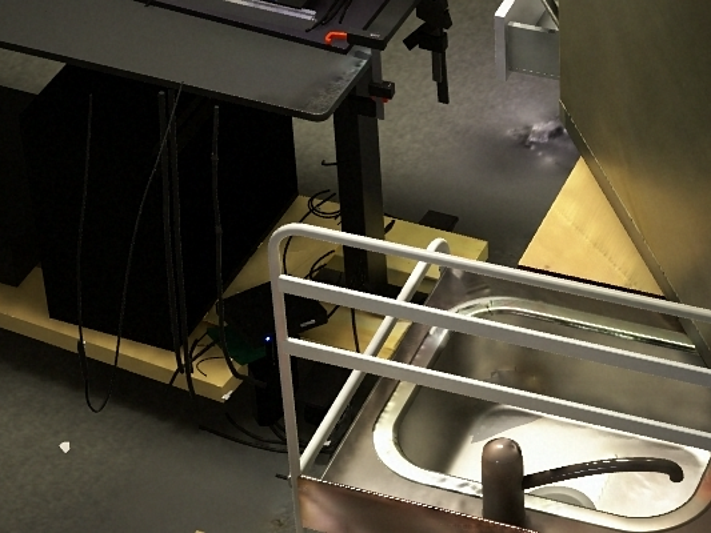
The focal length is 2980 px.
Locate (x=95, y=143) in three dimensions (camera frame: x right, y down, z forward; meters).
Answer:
(-0.440, -0.208, 5.037)

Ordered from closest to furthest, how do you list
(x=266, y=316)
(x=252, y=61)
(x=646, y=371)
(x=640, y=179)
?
(x=646, y=371)
(x=640, y=179)
(x=252, y=61)
(x=266, y=316)

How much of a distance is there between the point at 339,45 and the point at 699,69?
4.083ft

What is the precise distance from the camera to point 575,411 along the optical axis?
3505 millimetres

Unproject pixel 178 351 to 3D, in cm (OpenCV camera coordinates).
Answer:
(-30.7, 14.7, 516.4)

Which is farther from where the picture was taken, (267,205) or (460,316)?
(267,205)

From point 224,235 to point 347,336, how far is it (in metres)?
0.367

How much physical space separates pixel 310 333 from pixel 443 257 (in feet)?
6.108

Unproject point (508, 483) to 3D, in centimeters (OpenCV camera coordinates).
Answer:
(19.2, 27.1, 372.5)

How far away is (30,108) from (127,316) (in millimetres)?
426

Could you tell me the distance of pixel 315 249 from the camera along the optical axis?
546.2 centimetres

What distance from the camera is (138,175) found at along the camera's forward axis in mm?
5038

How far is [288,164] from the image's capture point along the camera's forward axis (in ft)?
18.256

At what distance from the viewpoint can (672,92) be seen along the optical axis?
3.858 metres

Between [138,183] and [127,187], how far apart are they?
0.027 meters

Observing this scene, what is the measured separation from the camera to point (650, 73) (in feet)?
12.916

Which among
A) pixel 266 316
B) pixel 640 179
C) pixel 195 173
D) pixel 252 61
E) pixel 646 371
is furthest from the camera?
pixel 195 173

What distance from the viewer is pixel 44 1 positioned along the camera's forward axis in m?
5.053

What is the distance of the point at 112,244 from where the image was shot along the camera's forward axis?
5171mm

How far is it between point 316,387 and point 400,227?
422 millimetres

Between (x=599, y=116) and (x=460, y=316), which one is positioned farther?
(x=599, y=116)

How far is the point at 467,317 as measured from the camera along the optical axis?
348.9cm

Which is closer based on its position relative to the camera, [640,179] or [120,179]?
[640,179]
